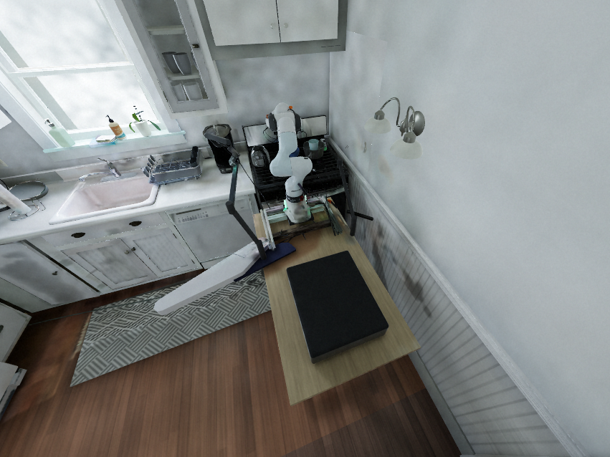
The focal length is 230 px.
> Could you estimate how far pixel 396,342 is from the camera?
(A) 1.0 m
(B) 1.8 m
A
> Tell me the distance between the camera and the cupboard door near 55,274.
(A) 1.3 m
(B) 1.9 m
B
> what is distance of the black case near 325,281 to the camera
(A) 6.6 m
(B) 3.7 m
(C) 1.1 m
(D) 2.0 m
C
> Which of pixel 317,219 and the round grey disc near 26,192 is the camera farther from?
(A) the round grey disc near 26,192
(B) pixel 317,219
A
> How far off is the wall cabinet near 164,35 from whoever took this picture?
(A) 5.1 m
(B) 2.6 m
(C) 1.3 m
(D) 0.7 m
C
> What's the depth of pixel 301,88 in this frame?
(A) 1.3 m
(B) 2.0 m
B
> Where along the depth axis is pixel 372,236, counting from the camera?
(A) 1.1 m
(B) 1.9 m
B
> Is pixel 131,291 less than 6 m from the camera?
(A) No
(B) Yes
B
